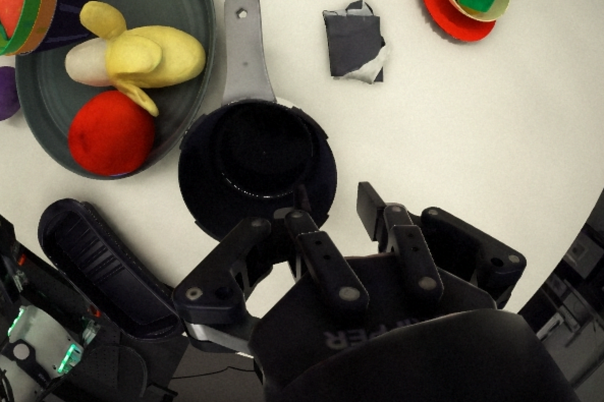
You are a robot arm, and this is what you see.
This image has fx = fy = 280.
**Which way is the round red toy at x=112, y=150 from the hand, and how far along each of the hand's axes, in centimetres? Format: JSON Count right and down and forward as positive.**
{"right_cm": -16, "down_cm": -3, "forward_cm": 3}

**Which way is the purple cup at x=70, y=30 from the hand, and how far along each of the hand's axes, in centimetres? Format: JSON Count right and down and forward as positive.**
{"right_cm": -21, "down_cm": -13, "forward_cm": 5}

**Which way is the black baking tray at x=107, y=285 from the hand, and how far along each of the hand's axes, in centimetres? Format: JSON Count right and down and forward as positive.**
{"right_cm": -30, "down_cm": 20, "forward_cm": 11}

